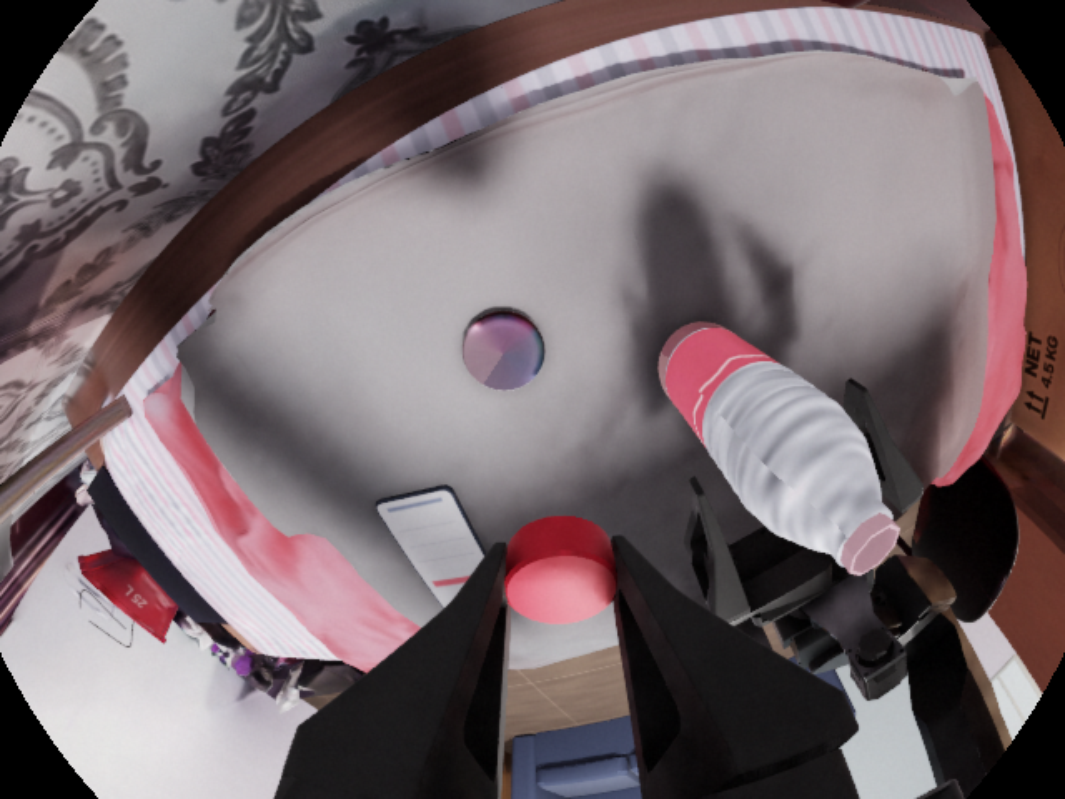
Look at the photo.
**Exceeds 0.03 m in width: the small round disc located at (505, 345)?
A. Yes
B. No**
A. Yes

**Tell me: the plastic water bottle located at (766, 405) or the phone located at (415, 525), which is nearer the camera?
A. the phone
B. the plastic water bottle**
B. the plastic water bottle

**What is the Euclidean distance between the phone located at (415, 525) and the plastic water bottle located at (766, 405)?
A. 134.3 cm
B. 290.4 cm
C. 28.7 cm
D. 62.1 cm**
C. 28.7 cm

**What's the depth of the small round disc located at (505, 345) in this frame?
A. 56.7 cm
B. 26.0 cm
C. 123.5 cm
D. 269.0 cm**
B. 26.0 cm

